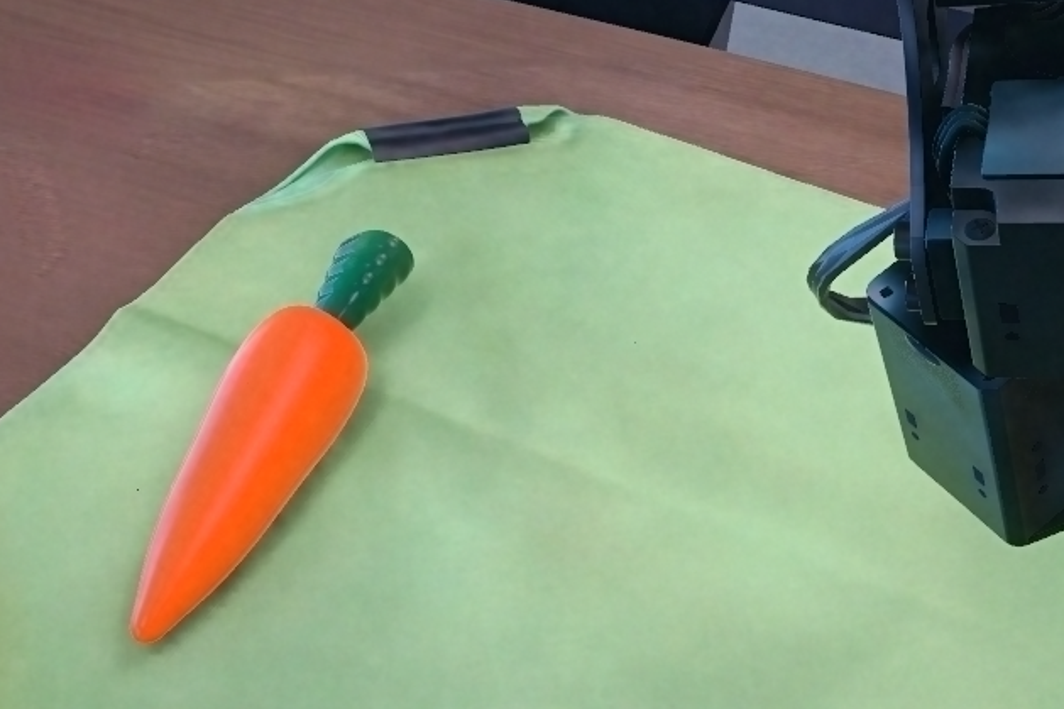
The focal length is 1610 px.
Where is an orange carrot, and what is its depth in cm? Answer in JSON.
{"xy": [310, 376], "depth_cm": 37.2}
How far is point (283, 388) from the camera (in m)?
0.37
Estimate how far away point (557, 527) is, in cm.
37.7
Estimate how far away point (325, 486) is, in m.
0.38
